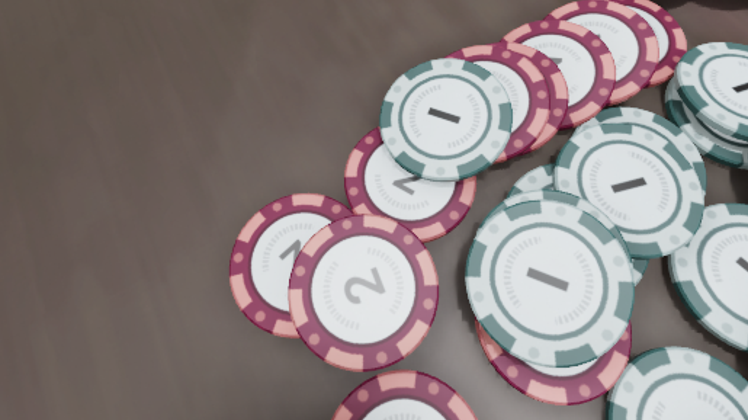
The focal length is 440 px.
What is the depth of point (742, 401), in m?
0.105
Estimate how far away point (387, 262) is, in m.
0.118
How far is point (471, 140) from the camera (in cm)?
12.7
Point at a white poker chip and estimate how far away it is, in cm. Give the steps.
Pixel: (581, 305)
Edges: (493, 340), (607, 226)
Span in the image = sqrt((607 - 493)^2 + (340 - 226)^2) = 161 px
Real span ≈ 3.9 cm
Depth = focal length * real span / span in the image = 440 * 3.9 / 161 = 10.7 cm
